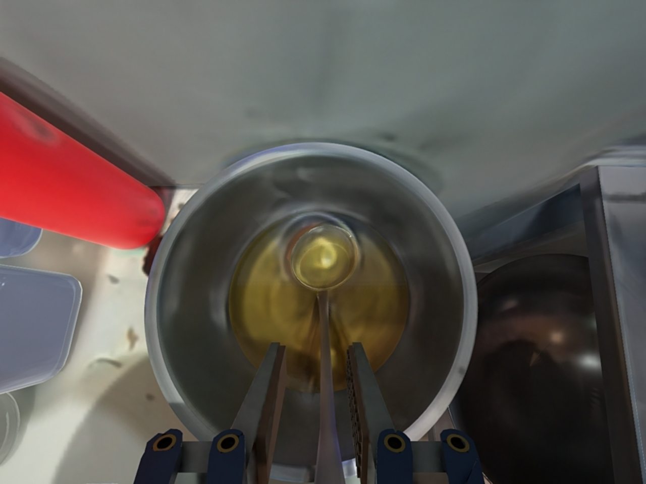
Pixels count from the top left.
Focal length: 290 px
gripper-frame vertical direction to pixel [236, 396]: down
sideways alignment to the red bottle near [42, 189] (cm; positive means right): -14.7
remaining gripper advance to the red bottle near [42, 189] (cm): 3.0
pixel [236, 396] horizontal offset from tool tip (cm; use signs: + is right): -5.1
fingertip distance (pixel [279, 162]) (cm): 12.3
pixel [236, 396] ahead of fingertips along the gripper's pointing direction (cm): 3.1
